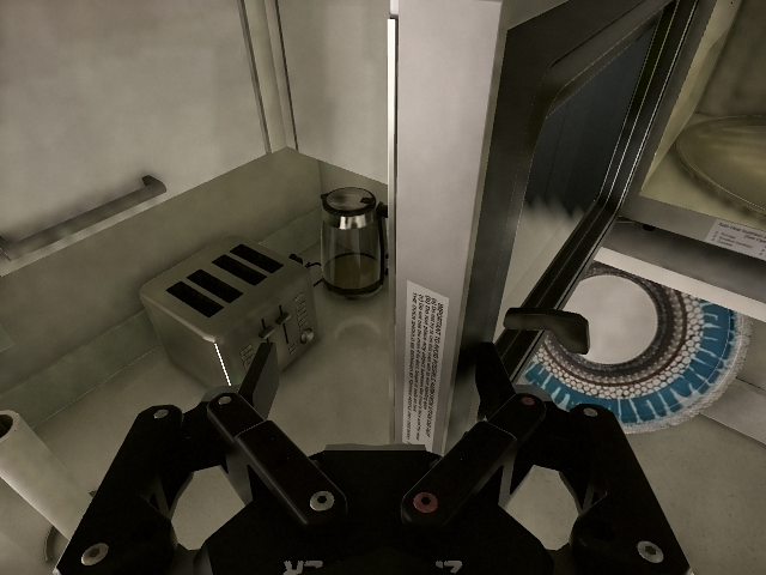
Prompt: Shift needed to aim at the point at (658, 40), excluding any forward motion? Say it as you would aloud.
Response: two hundred thirteen millimetres right, then one hundred thirty-nine millimetres up

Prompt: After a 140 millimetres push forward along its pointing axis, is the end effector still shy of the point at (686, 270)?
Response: yes

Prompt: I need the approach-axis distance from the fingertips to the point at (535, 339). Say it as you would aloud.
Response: one hundred ten millimetres

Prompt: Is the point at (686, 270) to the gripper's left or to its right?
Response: right

